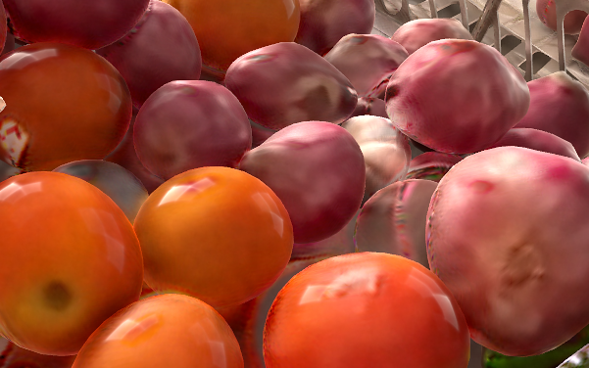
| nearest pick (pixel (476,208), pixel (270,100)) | Pixel (476,208). |
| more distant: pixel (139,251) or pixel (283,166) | Pixel (283,166). |
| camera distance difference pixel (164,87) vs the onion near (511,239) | 6cm. |
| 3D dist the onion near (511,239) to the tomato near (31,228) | 10cm. |
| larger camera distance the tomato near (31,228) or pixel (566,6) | Pixel (566,6). |
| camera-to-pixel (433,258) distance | 15cm. |
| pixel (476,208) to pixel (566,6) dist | 19cm. |
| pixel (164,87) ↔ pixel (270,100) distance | 4cm. |
